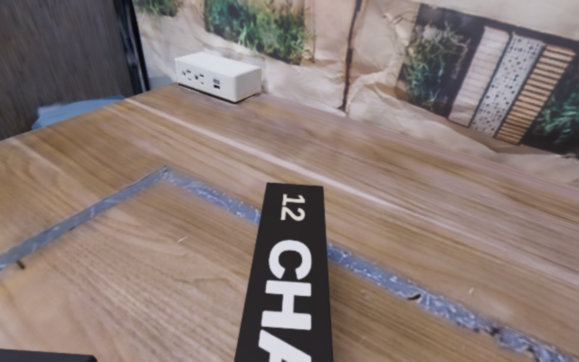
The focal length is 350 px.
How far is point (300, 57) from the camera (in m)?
0.538
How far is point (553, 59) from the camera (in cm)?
36.4
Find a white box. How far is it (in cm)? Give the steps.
Position in the image: (203, 69)
Opposite edges: (174, 65), (261, 89)
Size in the image = √((261 − 174)² + (89 − 65)²) = 90 px
Actual size ≈ 15.7 cm
Depth = focal length × actual size ÷ size in the image = 350 × 15.7 ÷ 90 = 61.1 cm
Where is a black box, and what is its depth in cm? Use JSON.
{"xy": [267, 332], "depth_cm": 16.0}
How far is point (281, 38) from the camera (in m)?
0.538
